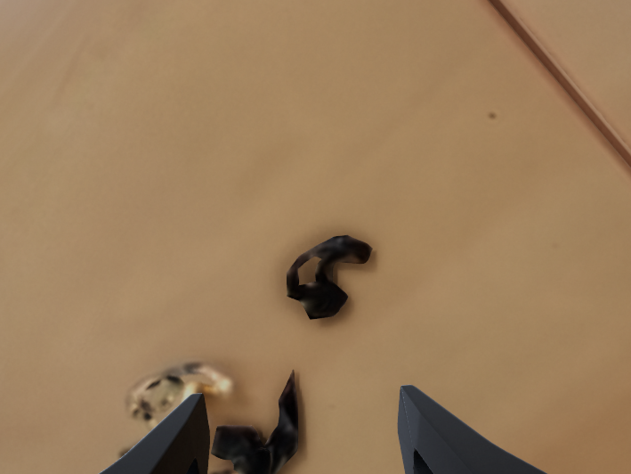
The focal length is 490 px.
Relative to my fingers, the spot at [219, 451] is on my left.
The off-center distance of the curled dark scrap at pixel [316, 304] from the gripper centerline is 0.9cm to the right.
From the hand camera's perspective, the spot at [219, 451] is offset from the gripper centerline by 7.9cm down.
